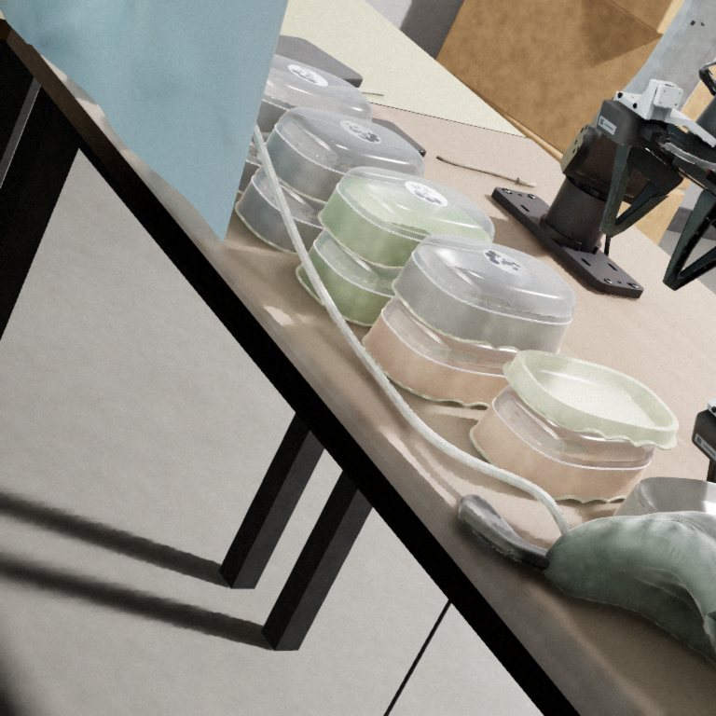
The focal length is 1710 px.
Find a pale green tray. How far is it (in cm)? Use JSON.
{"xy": [569, 384], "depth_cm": 128.2}
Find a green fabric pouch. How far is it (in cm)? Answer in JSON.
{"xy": [687, 556], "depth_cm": 105.7}
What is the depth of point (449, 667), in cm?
244.4
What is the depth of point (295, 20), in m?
2.109
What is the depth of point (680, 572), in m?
1.054
